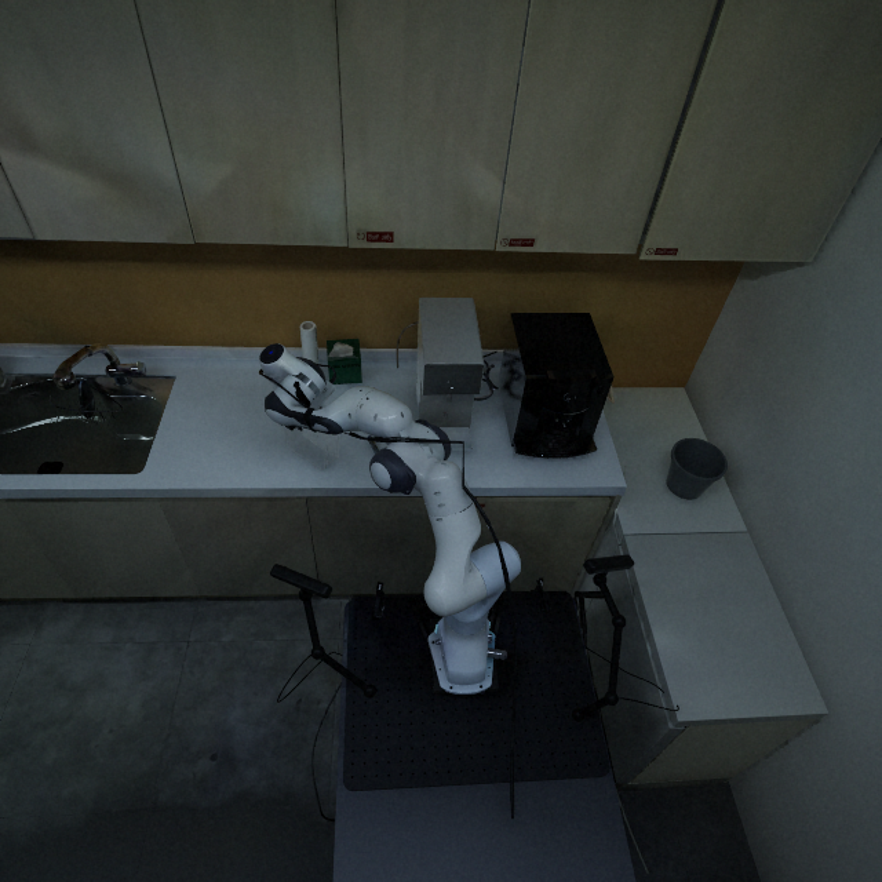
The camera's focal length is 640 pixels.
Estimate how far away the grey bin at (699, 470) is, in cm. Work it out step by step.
Physical span ≈ 21.4 cm
Edges: (669, 489), (713, 445)
Span in pixels = √((713 - 669)² + (489 - 445)²) = 62 px
Distance = focal length × physical span / span in pixels = 640 × 21.4 / 62 = 220.9 cm
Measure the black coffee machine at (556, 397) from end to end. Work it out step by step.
Physical span ≈ 49.0 cm
Edges: (556, 313), (556, 457)
Span in pixels = 457 - 313 = 144 px
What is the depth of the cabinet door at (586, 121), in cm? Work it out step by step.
Physical span ≈ 39.5 cm
Edges: (515, 112), (673, 134)
Span in pixels = √((673 - 515)² + (134 - 112)²) = 160 px
Distance = focal length × physical span / span in pixels = 640 × 39.5 / 160 = 158.0 cm
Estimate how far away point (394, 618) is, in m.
1.86
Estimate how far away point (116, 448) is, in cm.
233.2
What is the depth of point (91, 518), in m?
2.09
